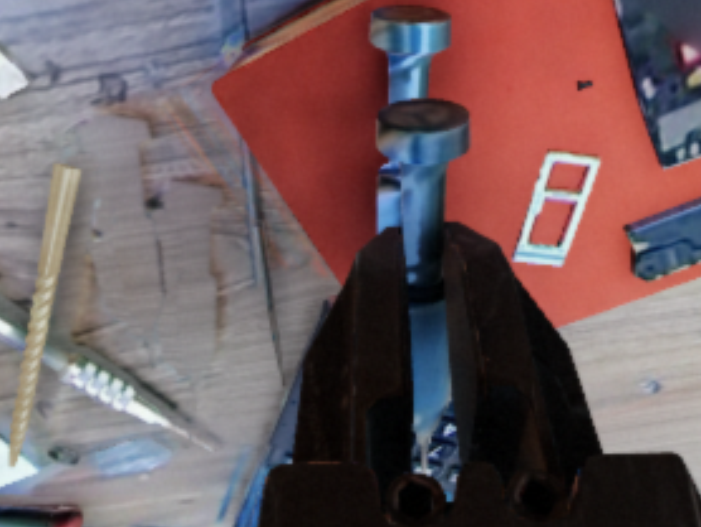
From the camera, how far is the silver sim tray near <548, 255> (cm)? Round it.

16

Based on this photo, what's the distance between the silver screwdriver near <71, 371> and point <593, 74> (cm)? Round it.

22

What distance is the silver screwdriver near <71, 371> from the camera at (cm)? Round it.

24

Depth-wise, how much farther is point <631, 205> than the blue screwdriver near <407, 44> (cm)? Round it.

4

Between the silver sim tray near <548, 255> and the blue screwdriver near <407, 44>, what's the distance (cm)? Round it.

8

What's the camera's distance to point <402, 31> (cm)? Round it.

11

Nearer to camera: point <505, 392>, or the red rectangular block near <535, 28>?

point <505, 392>

